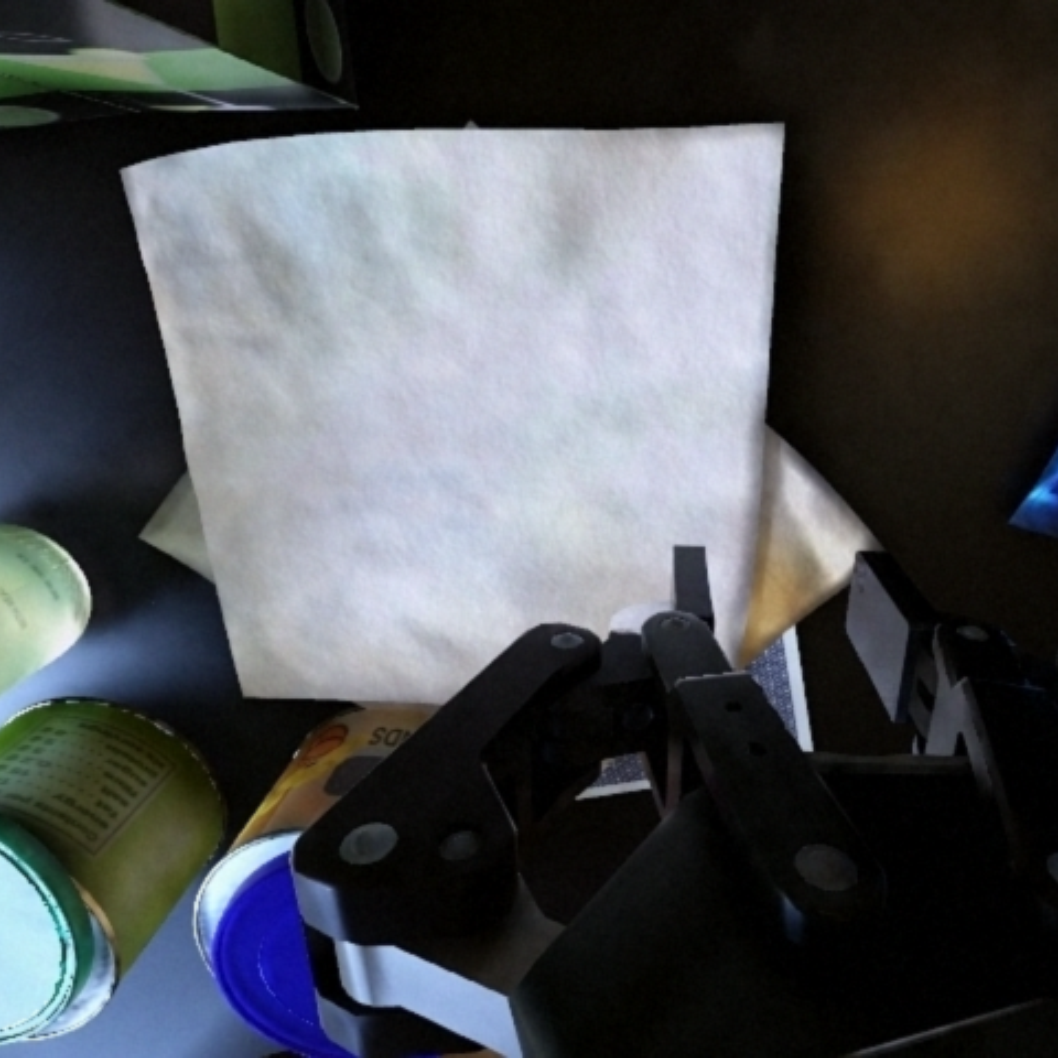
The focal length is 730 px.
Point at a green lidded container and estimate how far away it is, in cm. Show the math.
Location: (47, 765)
Opposite edges: (42, 701), (139, 954)
Size in pixels = sqrt((139 - 42)^2 + (954 - 701)^2) = 271 px
Physical size: about 9.1 cm
Depth = focal length * physical size / size in pixels = 730 * 9.1 / 271 = 24.5 cm
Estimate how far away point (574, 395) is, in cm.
20.5
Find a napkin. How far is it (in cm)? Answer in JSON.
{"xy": [794, 525], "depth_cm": 22.1}
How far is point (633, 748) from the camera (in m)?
0.125
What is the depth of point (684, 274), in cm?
19.3
